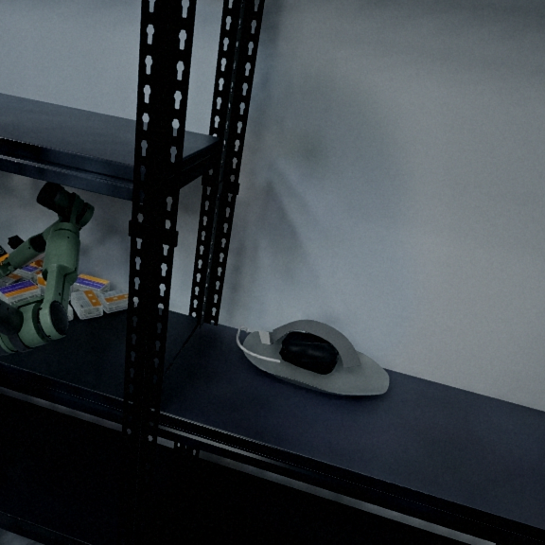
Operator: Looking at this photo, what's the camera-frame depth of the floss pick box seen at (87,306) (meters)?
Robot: 1.135 m
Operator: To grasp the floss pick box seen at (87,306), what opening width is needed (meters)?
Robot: 0.069 m
